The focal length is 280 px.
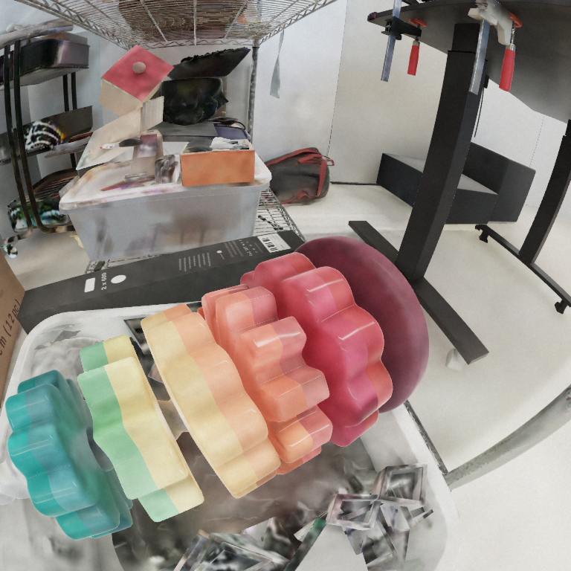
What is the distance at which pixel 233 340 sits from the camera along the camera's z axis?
141 millimetres

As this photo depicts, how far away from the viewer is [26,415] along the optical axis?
0.265ft

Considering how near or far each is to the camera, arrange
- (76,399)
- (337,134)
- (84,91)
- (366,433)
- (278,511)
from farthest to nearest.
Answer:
(337,134)
(84,91)
(366,433)
(278,511)
(76,399)

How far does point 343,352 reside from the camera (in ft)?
0.429

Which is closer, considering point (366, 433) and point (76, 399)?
point (76, 399)

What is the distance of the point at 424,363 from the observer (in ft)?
0.540

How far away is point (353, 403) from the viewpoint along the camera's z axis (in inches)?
5.31

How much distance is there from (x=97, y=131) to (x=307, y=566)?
2.280ft

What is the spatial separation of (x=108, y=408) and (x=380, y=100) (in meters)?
1.666

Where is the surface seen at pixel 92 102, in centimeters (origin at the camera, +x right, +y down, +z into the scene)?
(-86.7, -82.4, 85.7)

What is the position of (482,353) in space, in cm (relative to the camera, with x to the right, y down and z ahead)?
(43.2, 14.9, 49.6)

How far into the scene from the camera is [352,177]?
151.3 cm

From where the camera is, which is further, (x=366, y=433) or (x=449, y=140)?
(x=449, y=140)

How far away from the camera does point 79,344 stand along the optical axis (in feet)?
0.793

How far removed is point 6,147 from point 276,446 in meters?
1.140

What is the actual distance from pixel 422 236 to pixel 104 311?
657 mm

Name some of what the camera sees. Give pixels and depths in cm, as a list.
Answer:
- orange open-topped box (221, 157): 43.6 cm
- stacking gear (154, 451): 10.0 cm
- bracket (395, 475): 15.6 cm

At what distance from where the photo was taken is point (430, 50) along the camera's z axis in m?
1.058
